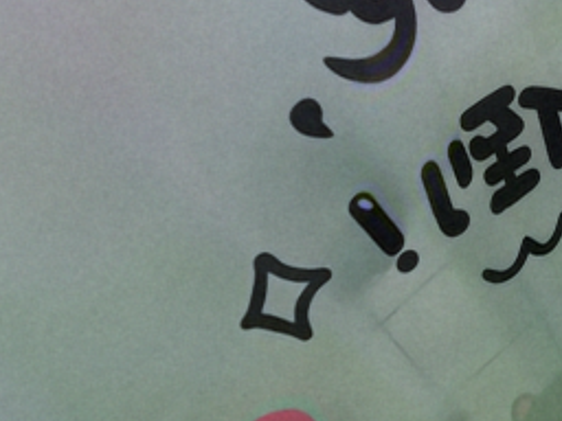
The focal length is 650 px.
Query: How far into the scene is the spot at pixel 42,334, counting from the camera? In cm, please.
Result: That's 41.0 centimeters.
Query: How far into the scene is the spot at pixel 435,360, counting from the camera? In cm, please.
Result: That's 53.1 centimeters.
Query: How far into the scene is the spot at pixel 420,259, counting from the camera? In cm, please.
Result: That's 49.1 centimeters.
